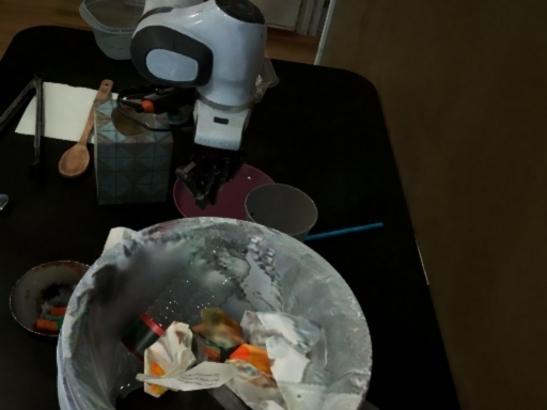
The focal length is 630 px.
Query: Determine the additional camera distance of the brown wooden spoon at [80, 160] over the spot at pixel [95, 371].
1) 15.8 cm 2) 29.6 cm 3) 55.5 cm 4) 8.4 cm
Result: 3) 55.5 cm
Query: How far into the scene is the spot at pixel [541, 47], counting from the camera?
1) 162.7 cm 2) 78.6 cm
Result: 2) 78.6 cm
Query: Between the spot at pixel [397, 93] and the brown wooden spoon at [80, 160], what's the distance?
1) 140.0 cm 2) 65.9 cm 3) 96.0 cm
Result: 2) 65.9 cm
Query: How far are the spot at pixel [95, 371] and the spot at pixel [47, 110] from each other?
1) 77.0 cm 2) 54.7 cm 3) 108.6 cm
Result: 1) 77.0 cm
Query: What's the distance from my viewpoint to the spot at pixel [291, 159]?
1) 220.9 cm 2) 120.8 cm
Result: 2) 120.8 cm
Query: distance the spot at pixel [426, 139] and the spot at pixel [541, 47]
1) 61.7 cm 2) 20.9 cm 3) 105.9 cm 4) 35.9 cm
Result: 4) 35.9 cm
